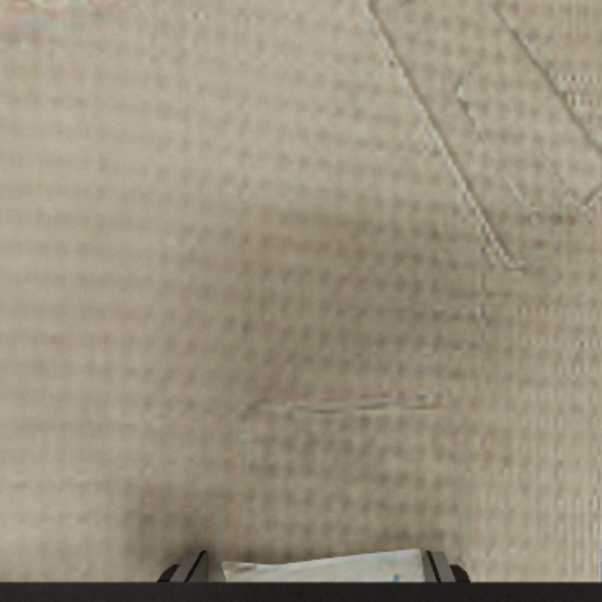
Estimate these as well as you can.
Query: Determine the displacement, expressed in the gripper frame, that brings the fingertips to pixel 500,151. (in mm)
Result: right 78mm / up 172mm / forward 9mm
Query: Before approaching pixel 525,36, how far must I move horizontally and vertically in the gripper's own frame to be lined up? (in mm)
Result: right 90mm / up 222mm
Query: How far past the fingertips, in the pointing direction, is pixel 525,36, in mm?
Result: roughly 10mm
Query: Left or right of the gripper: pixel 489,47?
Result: right
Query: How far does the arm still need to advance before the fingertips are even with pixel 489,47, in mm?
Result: roughly 8mm
